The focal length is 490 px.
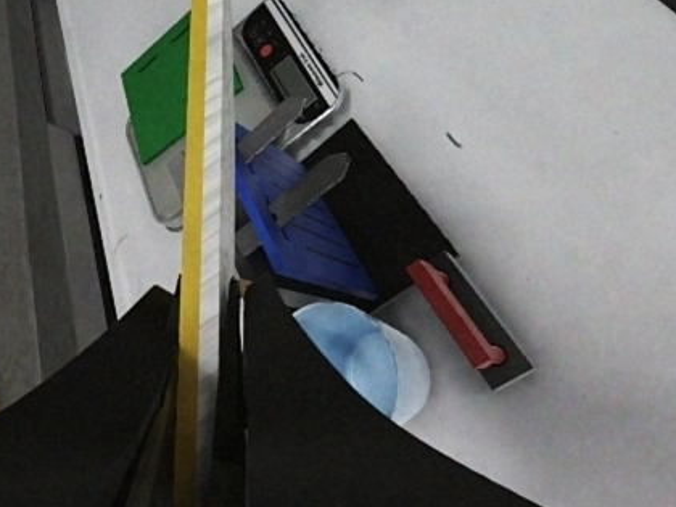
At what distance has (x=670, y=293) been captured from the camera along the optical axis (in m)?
0.29

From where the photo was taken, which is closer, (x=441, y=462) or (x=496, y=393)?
(x=441, y=462)

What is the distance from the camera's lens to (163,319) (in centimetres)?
7.4

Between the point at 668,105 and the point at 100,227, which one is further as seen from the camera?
the point at 100,227

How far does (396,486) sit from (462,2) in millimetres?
389

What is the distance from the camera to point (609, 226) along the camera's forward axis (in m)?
0.30

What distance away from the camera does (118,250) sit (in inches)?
18.64

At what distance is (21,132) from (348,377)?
399 millimetres

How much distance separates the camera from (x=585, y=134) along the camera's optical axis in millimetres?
313

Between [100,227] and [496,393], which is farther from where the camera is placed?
[100,227]

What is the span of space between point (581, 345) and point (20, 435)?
299 millimetres

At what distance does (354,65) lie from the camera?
389 mm

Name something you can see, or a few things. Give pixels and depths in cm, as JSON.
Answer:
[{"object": "red bar", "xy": [449, 316], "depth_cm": 26.4}]

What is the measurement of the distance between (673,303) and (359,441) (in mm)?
290

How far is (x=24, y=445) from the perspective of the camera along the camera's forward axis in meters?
0.04

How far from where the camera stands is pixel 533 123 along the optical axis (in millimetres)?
326

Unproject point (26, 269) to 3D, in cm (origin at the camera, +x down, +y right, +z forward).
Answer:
(1.4, -27.0, 38.2)

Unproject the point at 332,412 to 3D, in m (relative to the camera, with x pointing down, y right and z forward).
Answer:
(0.015, -0.001, 0.049)
